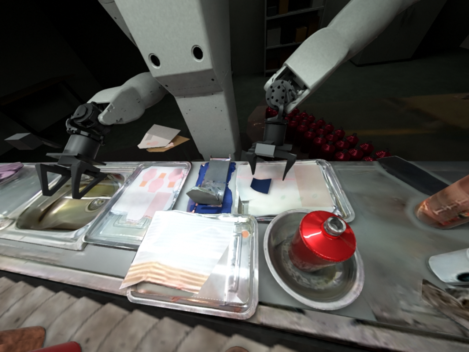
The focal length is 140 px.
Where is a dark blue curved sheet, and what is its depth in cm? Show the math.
Location: (257, 183)
Edges: (251, 182), (269, 186)
Apparent size = sqrt((269 - 251)^2 + (186 - 182)^2) = 18 px
True size ≈ 6.4 cm
Distance from the camera = focal length * true size / apparent size = 140 * 6.4 / 18 = 49.8 cm
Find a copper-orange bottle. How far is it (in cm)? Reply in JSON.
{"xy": [442, 204], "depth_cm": 33.9}
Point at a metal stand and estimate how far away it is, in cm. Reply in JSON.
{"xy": [211, 179], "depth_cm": 56.8}
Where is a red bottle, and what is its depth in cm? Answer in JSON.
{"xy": [325, 150], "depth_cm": 96.2}
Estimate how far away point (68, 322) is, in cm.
32.4
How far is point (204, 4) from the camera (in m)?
0.305
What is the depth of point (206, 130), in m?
0.588
